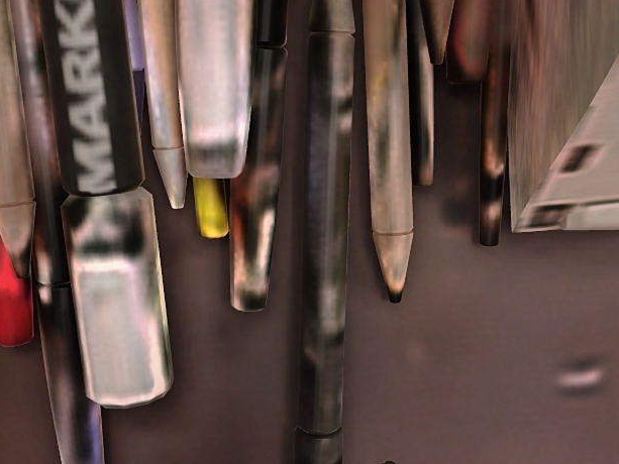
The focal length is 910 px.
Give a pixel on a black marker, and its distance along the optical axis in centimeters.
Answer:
[99, 71], 16.5 centimeters

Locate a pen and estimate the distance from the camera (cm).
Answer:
[323,131], 17.7 cm

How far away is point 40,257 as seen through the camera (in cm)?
18.2

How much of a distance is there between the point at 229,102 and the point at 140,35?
0.084ft

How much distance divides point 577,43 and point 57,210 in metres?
0.104

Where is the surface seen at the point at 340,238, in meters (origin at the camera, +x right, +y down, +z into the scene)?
(0.006, 0.001, 0.182)

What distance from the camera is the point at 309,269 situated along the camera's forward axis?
7.22 inches

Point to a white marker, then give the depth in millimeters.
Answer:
[231, 19], 165 millimeters

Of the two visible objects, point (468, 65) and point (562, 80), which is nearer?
point (562, 80)

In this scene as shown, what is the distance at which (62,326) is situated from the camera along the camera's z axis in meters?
0.184

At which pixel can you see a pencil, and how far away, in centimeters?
(392, 92), 17.7 centimeters

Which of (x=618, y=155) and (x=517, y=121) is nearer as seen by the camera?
(x=618, y=155)

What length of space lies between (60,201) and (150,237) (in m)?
0.021

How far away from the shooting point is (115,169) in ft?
0.553

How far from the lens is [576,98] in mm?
132

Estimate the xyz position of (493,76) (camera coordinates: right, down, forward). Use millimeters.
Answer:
(36, -31, 180)

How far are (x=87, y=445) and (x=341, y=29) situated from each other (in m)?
0.099

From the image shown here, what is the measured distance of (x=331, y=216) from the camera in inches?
7.11

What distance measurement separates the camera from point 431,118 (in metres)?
0.182

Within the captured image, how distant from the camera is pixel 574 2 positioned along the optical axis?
13.5 cm
